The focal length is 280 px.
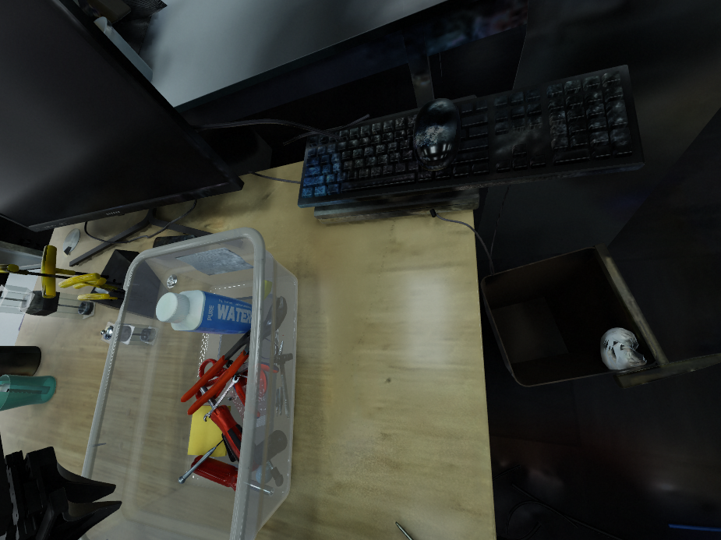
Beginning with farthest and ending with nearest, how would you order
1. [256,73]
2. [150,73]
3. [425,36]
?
[150,73] → [256,73] → [425,36]

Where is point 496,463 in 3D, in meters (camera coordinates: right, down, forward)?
(0.470, 0.669, 0.949)

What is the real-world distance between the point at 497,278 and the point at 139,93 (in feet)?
2.59

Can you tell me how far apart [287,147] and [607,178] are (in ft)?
5.19

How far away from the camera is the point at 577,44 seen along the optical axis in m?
0.49

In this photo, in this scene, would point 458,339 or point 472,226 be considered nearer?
point 458,339

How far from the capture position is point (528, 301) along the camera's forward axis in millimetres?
1050

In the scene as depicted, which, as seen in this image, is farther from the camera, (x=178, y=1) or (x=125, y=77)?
(x=178, y=1)

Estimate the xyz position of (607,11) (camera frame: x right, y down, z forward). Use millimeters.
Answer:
(386, -403, 452)

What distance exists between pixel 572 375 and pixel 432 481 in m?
0.48

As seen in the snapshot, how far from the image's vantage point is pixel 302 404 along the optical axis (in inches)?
16.84

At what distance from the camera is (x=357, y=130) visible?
1.491 feet

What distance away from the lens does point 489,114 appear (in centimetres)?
38.6

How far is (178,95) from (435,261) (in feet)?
2.99

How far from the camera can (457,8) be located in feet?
1.96

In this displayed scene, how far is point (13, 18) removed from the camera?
30.4 cm

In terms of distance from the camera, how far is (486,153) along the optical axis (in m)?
0.37
